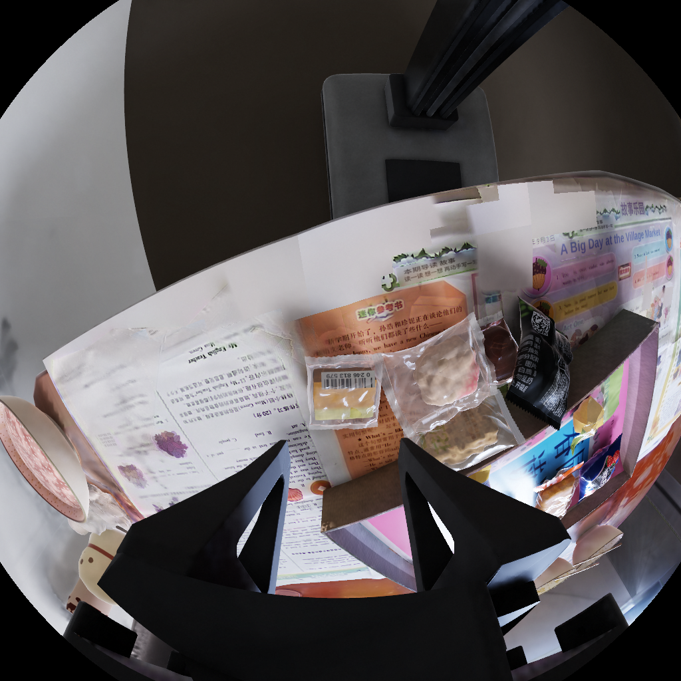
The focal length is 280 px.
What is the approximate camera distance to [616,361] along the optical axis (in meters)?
0.127

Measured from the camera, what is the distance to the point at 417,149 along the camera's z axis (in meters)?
0.571

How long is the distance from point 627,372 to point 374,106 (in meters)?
0.744

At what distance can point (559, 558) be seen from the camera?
28.5cm

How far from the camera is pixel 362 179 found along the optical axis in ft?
1.973

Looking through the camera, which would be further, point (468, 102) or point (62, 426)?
point (468, 102)

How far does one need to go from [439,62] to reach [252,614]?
0.574 metres

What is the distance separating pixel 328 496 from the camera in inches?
7.69

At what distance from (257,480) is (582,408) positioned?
0.789ft

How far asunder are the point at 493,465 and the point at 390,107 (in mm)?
729

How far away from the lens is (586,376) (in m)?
0.140

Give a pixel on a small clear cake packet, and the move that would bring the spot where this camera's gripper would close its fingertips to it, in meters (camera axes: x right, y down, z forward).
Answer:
(330, 384), offset (-0.007, -0.024, 0.029)

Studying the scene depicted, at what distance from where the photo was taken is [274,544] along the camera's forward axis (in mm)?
78

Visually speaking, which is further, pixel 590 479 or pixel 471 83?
pixel 471 83

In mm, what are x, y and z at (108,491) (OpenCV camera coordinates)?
(-293, 191, 229)

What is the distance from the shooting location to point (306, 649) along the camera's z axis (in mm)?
23

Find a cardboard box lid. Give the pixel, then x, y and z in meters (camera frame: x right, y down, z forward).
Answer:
(623, 336), at (0.216, -0.003, 0.135)

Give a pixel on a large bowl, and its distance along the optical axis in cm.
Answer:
(62, 470), 15.1 cm

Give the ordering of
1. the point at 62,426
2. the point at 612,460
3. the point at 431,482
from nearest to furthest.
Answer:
the point at 431,482 → the point at 612,460 → the point at 62,426

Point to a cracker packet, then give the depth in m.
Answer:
[550,501], 0.183 m

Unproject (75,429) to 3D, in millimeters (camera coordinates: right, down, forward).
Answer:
(-288, 97, 195)

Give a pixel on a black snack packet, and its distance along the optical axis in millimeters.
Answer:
(552,360), 125 millimeters
